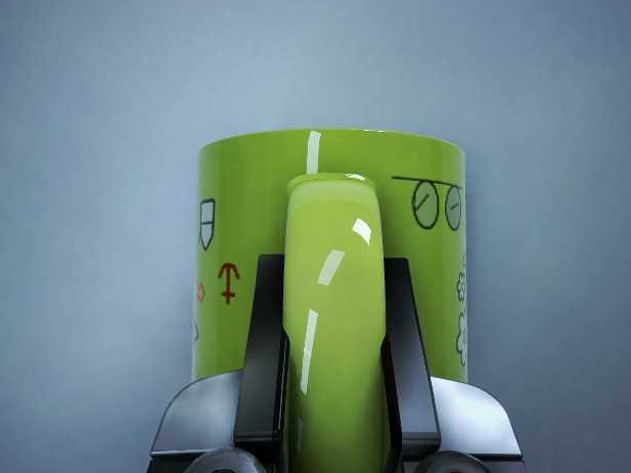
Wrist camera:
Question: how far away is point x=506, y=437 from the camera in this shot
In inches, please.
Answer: 2.8 in

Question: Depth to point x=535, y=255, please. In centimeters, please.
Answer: 19.6 cm

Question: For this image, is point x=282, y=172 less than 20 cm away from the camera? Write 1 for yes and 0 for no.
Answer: 1

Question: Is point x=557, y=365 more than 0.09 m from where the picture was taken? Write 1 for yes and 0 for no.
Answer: 1

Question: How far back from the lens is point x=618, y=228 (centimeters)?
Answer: 19.5 cm

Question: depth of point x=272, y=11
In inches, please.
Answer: 7.9 in

